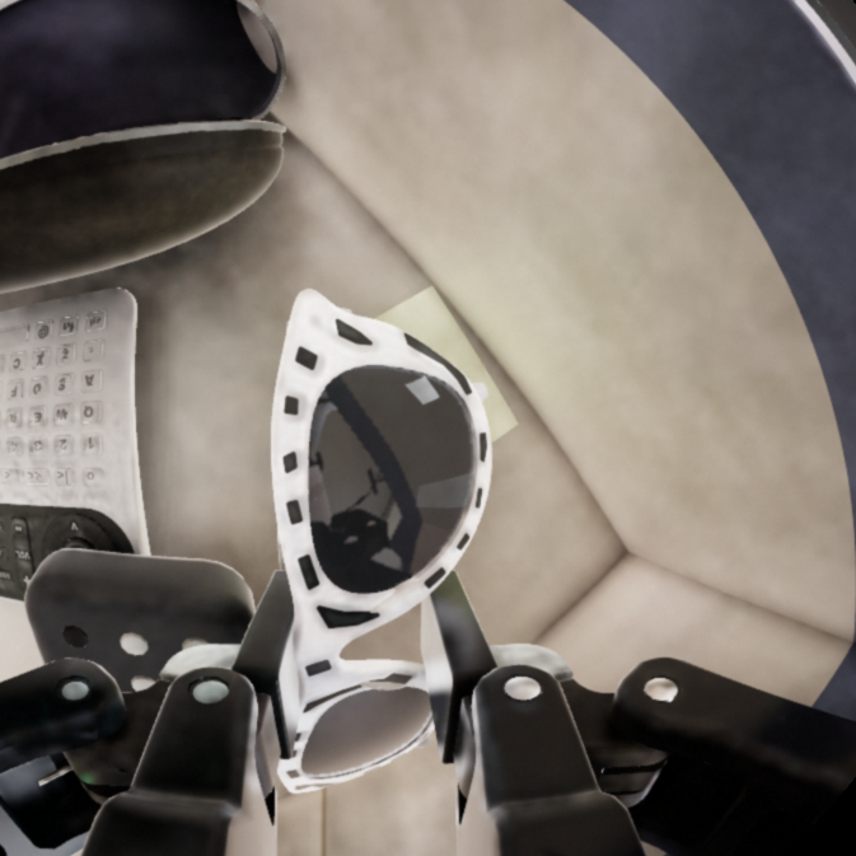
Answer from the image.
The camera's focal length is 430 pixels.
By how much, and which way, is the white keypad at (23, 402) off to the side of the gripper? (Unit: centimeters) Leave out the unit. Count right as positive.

-9.8

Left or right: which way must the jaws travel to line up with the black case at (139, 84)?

left

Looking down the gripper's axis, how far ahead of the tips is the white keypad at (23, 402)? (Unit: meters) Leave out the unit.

0.010

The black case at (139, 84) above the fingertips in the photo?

yes

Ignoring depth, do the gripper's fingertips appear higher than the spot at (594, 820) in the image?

yes

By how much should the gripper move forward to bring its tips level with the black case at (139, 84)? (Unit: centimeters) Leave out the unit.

2.3

